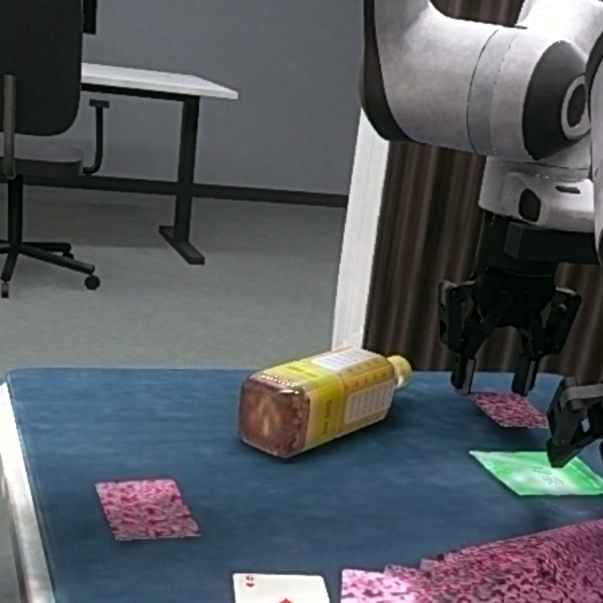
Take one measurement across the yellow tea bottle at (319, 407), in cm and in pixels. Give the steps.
Real size ≈ 7.5 cm
Endpoints: (305, 358), (329, 441)
Size in pixels = √((329 − 305)² + (441 − 358)²) = 86 px
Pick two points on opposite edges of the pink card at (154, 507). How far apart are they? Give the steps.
Real size ≈ 5.6 cm
Endpoints: (105, 511), (187, 506)
Size in pixels = √((187 − 105)² + (511 − 506)²) = 82 px
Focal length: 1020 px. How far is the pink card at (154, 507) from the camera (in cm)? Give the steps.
Depth = focal length × real size ÷ size in pixels = 1020 × 5.6 ÷ 82 = 69.7 cm
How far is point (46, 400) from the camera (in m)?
0.863
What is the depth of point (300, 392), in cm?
79.3
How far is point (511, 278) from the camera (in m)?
0.917
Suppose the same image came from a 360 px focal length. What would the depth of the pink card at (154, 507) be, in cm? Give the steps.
Depth = focal length × real size ÷ size in pixels = 360 × 5.6 ÷ 82 = 24.6 cm
